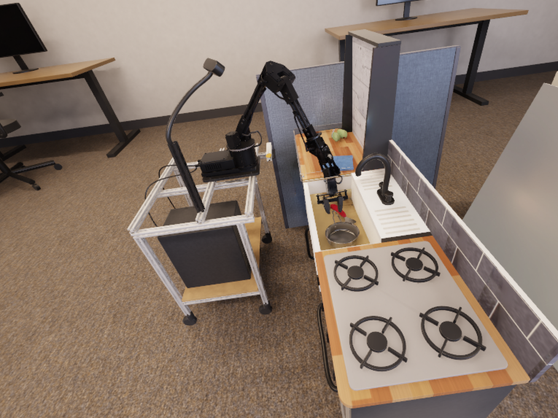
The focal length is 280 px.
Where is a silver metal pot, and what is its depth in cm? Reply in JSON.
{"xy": [347, 235], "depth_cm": 81.8}
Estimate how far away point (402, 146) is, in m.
1.34
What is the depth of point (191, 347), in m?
1.05
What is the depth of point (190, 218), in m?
0.96
